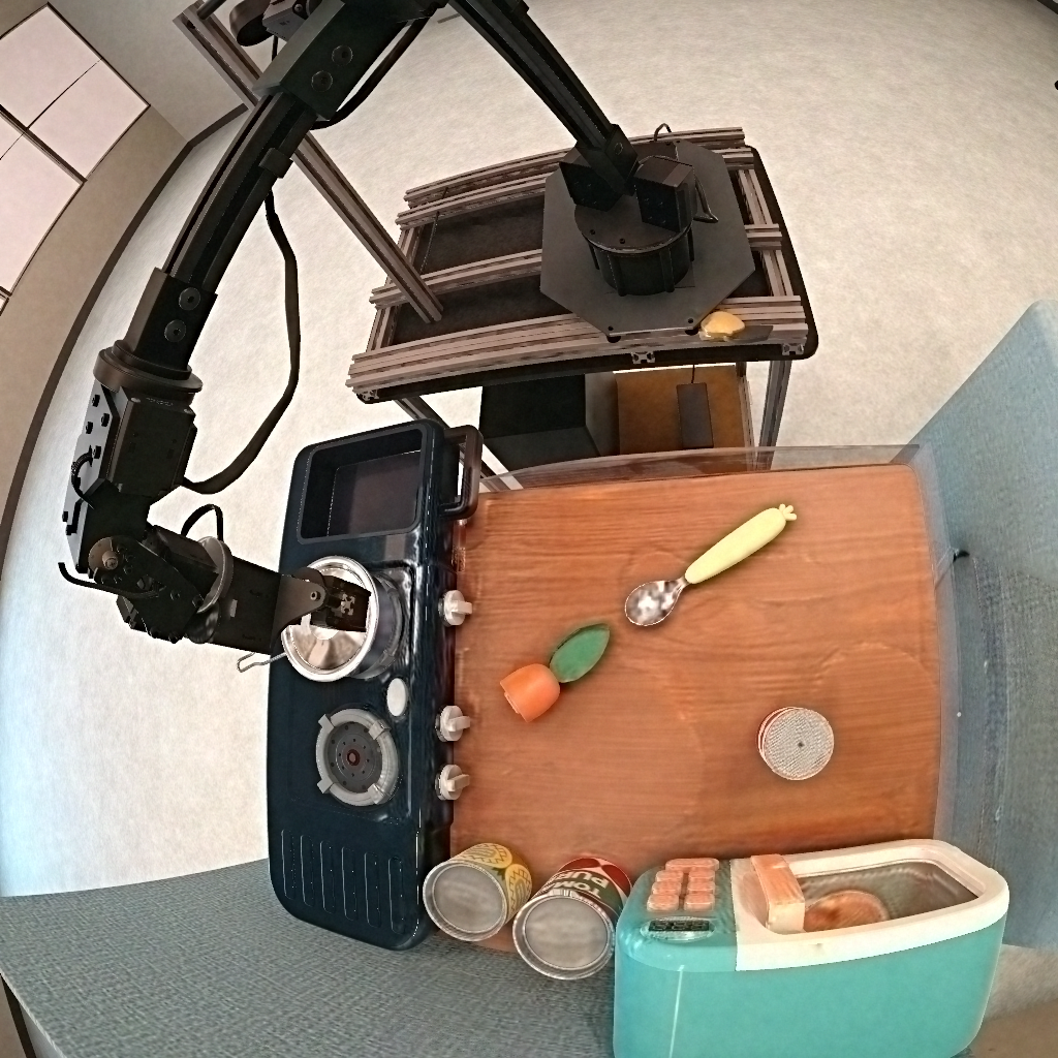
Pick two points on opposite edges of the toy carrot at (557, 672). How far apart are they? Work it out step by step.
Physical span ≈ 8.6 cm
Opposite edges: (510, 704), (608, 638)
Span in the image = √((608 - 510)² + (704 - 638)²) = 118 px
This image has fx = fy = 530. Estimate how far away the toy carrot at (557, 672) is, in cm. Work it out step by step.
Depth = focal length · physical span / span in the image = 530 · 8.6 / 118 = 38.6 cm
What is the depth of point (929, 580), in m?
0.321
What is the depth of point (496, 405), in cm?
76.0
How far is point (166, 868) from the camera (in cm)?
127.1
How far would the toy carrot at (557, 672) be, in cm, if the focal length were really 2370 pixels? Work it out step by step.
Depth = focal length · physical span / span in the image = 2370 · 8.6 / 118 = 172.7 cm
